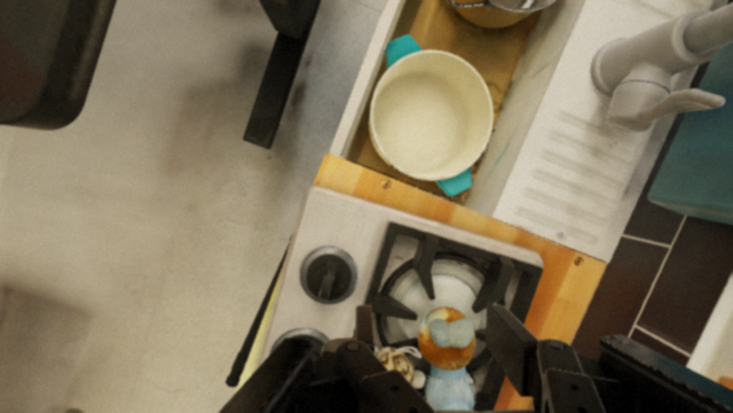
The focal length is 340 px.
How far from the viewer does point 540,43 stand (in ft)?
1.202

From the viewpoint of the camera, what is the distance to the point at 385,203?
12.21 inches

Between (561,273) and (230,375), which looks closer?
(561,273)

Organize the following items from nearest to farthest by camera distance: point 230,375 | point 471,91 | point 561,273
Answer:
1. point 561,273
2. point 471,91
3. point 230,375

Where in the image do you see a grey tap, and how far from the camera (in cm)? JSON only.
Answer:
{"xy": [628, 117], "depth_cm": 25.2}

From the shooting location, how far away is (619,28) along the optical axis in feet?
0.989

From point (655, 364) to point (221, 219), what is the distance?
2.965 ft

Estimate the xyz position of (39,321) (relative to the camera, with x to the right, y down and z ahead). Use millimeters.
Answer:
(-847, 298, 891)

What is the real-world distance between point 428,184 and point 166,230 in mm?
761

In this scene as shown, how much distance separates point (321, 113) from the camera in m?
0.864

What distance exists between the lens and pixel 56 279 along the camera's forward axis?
882 mm

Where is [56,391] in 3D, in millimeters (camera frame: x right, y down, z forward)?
(-821, 490, 911)

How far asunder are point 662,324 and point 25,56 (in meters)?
0.409

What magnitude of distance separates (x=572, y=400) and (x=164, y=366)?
42.71 inches

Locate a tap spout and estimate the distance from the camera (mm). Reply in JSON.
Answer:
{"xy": [701, 38], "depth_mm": 219}

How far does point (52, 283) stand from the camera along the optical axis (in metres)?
0.882

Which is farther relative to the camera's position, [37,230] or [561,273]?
[37,230]

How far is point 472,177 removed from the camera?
0.407 m

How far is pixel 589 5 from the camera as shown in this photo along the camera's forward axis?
0.981ft
